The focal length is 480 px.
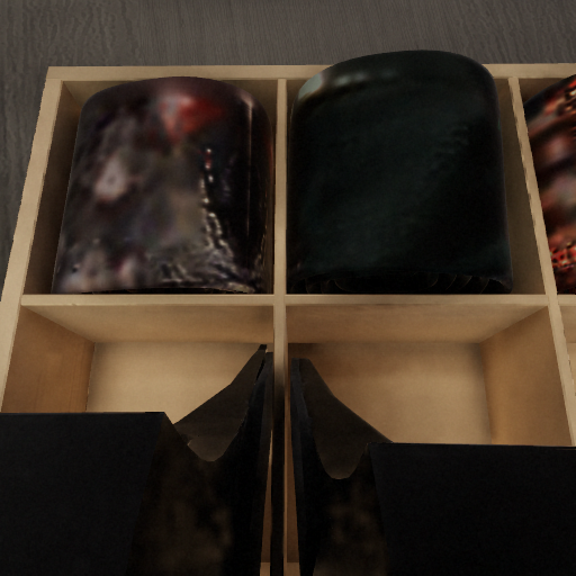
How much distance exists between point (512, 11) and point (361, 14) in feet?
0.299

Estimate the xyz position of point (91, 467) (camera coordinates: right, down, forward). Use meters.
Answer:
(-0.013, 0.012, 0.032)

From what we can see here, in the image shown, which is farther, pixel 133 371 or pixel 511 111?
pixel 133 371

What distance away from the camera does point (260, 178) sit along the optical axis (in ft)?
0.500

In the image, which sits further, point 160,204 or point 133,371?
point 133,371

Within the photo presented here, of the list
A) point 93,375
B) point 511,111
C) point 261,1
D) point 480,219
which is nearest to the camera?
point 480,219

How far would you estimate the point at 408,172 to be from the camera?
0.429ft

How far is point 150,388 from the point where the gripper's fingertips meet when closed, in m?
0.063

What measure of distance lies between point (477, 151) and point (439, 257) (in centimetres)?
3.5

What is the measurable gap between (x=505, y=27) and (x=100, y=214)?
0.266m

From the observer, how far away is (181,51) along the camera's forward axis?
10.29 inches

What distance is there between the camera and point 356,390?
17.3 cm

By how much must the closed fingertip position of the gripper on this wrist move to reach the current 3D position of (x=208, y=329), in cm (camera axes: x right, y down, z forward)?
(-2.4, -0.3, 1.9)

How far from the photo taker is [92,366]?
177 mm

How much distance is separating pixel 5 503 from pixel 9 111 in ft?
0.883

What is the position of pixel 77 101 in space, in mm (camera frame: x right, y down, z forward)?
(-73, -65, 165)

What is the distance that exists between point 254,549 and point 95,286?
0.261ft

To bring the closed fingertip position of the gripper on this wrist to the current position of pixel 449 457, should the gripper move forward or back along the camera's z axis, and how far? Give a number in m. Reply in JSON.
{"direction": "back", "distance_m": 0.107}

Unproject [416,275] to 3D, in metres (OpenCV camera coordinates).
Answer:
(0.044, -0.004, 0.165)

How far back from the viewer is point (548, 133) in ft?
0.466

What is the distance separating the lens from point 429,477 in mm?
32

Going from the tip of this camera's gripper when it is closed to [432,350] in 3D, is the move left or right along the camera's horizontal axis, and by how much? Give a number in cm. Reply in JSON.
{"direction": "right", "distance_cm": 5.6}

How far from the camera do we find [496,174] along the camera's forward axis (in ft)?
0.449

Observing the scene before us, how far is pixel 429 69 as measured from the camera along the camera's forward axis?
0.138 m

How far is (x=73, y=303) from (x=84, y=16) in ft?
0.688

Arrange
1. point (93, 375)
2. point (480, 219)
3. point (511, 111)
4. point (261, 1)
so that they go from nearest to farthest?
point (480, 219) → point (511, 111) → point (93, 375) → point (261, 1)

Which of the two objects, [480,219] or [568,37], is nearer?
[480,219]
